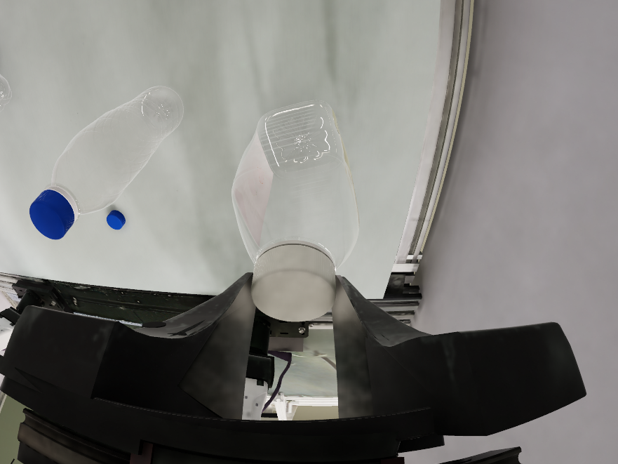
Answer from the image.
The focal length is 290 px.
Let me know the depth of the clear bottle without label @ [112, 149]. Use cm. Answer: Around 16.3 cm
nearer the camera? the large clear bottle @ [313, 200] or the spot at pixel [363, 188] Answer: The large clear bottle @ [313, 200]
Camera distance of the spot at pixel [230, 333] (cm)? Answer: Around 9.7 cm
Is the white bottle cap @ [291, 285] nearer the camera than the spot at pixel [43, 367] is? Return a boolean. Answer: False
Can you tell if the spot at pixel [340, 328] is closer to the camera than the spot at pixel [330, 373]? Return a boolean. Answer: True
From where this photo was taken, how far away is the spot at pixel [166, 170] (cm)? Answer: Around 33.8 cm
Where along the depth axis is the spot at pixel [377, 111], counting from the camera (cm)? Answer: Around 29.6 cm
